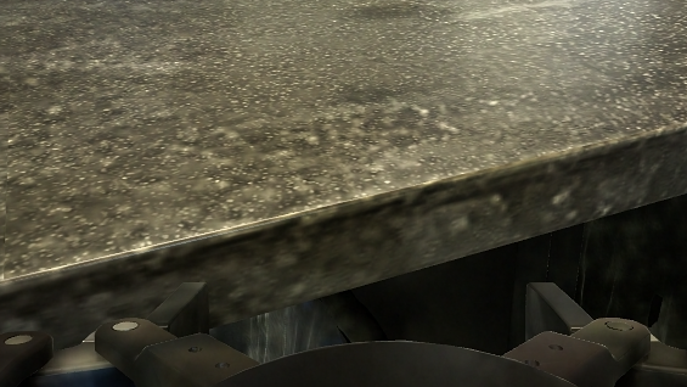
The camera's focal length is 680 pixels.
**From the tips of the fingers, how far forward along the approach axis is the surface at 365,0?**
32.2 centimetres.

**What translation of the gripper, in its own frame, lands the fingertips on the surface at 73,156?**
Left by 10.9 centimetres, up by 3.9 centimetres and forward by 6.1 centimetres.

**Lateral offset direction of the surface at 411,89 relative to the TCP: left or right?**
Right.

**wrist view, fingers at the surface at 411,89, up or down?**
Up.

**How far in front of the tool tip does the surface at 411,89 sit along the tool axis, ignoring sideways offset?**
12.8 centimetres.

